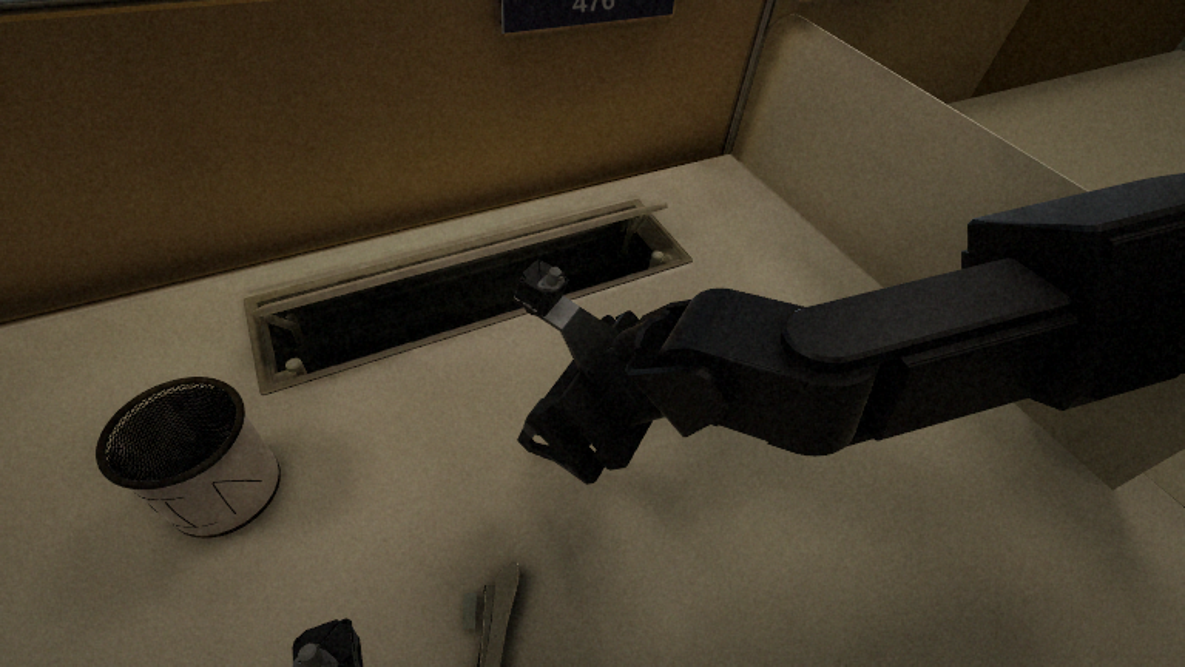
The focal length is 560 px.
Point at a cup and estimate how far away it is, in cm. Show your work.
Pixel: (238, 477)
Edge pixels: (127, 403), (269, 503)
Size in pixels = √((269 - 127)² + (503 - 403)²) = 174 px
Real size ≈ 12.5 cm
Depth = focal length × real size / size in pixels = 560 × 12.5 / 174 = 40.2 cm
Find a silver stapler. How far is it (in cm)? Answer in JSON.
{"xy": [500, 596], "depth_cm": 41.7}
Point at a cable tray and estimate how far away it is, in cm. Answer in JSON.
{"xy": [287, 325], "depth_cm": 58.0}
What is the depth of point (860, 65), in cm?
64.7
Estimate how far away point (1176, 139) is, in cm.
105.3
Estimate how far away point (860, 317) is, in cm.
29.2
